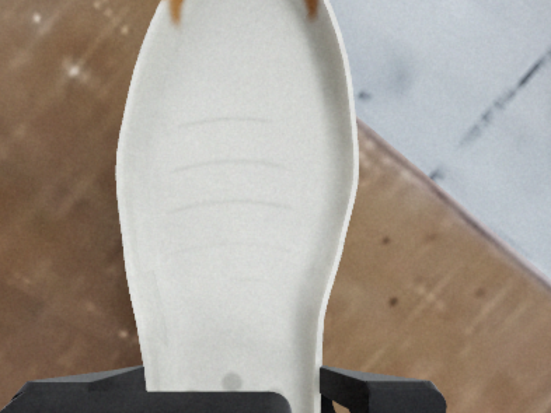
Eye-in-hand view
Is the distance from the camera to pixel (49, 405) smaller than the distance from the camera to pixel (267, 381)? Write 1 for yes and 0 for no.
1
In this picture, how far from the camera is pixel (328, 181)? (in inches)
8.3 in
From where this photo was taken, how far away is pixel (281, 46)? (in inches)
8.3 in
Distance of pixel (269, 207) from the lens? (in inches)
8.2 in
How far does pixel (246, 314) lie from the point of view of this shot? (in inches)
7.8 in
